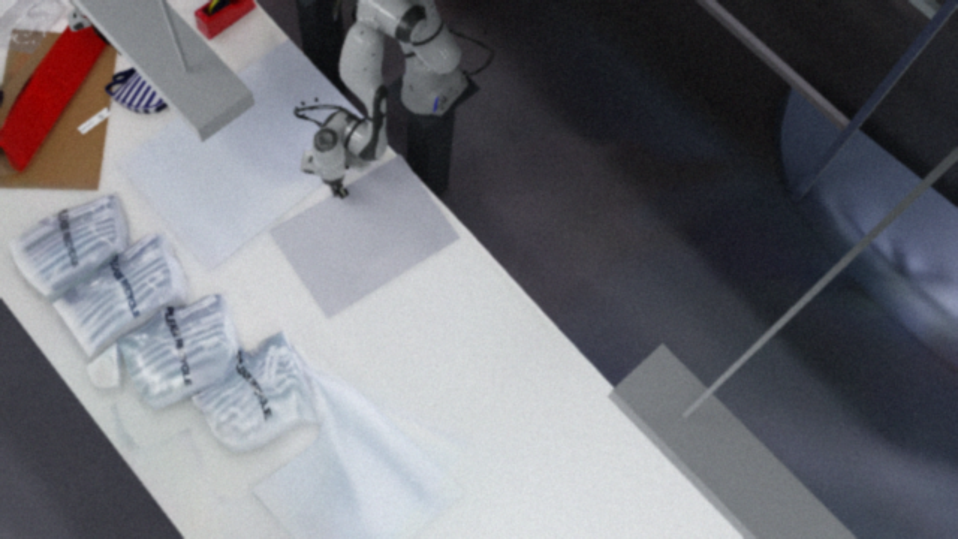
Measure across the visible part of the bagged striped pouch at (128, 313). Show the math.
True size: about 35.8 cm
Edge pixels: (83, 348), (183, 271)
Apparent size = sqrt((183 - 83)^2 + (348 - 271)^2) = 126 px
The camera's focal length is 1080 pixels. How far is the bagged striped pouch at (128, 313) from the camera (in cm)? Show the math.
Distance from the camera = focal length * true size / apparent size = 1080 * 35.8 / 126 = 306.9 cm
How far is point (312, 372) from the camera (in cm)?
312.2
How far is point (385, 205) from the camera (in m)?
3.323
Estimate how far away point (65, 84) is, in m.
3.376
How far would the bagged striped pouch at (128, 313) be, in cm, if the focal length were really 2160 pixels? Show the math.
Distance from the camera = focal length * true size / apparent size = 2160 * 35.8 / 126 = 613.7 cm
